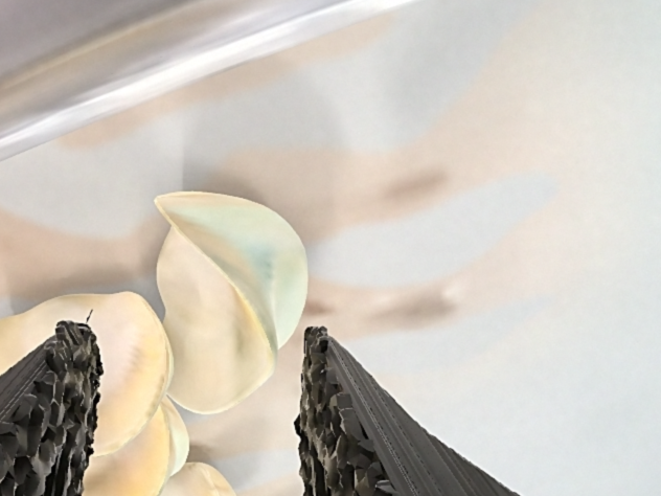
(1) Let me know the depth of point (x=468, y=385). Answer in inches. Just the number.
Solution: 6.6
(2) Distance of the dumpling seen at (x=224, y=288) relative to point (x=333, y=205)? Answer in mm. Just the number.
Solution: 30
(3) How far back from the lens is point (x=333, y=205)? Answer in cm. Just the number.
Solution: 13.0
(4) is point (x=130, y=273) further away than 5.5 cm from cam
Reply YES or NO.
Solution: YES.
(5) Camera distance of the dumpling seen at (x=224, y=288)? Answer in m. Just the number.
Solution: 0.117
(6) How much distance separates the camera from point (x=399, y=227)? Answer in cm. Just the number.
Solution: 13.5
